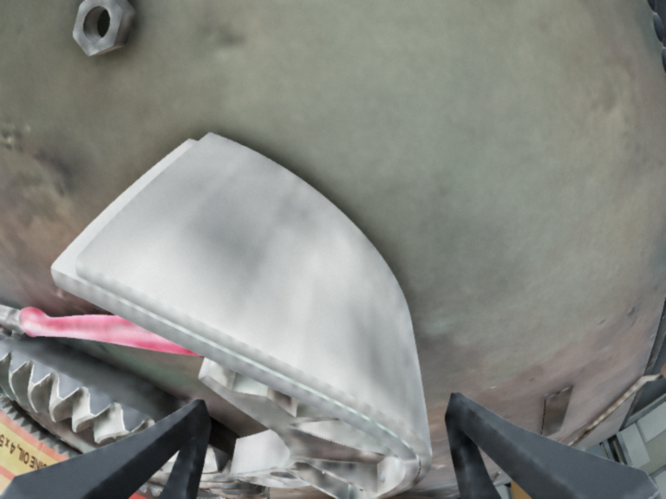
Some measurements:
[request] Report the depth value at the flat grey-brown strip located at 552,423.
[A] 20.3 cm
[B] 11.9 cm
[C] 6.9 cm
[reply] [A]
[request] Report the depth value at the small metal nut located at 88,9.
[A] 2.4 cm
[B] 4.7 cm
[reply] [B]
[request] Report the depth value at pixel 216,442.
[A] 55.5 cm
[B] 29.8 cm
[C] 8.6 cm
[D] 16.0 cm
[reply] [D]
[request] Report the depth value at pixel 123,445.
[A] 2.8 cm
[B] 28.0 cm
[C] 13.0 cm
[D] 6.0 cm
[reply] [D]
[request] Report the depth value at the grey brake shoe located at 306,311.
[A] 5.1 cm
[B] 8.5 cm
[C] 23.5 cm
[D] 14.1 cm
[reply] [A]
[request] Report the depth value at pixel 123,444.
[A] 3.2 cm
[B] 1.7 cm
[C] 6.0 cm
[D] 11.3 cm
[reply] [C]
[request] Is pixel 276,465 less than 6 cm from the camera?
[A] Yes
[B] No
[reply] [B]
